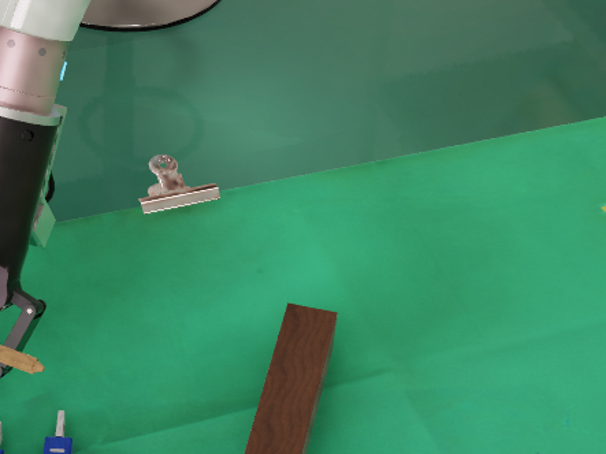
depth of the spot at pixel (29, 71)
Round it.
1.2 m

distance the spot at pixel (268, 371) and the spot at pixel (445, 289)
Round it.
0.2 m

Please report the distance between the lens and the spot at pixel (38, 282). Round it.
1.5 m

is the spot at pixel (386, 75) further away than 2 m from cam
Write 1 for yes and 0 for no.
1

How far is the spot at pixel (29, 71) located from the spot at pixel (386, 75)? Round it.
1.8 m

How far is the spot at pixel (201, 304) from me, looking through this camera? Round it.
1.5 m

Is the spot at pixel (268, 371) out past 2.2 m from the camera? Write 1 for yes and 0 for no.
0

